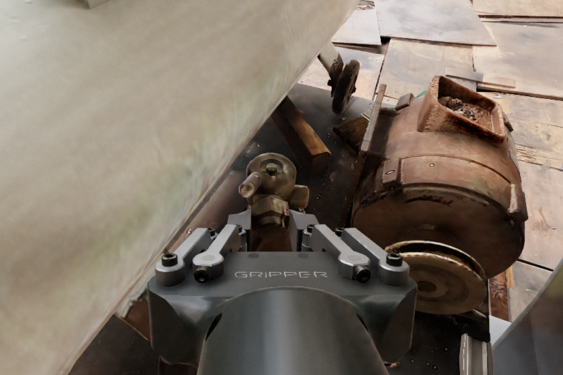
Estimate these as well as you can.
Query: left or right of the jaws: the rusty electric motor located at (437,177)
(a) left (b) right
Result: (b)
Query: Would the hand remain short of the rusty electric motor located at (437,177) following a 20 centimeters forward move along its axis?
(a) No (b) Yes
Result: (a)
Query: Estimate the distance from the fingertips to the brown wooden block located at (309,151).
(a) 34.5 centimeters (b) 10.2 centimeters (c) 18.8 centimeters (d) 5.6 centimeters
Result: (a)
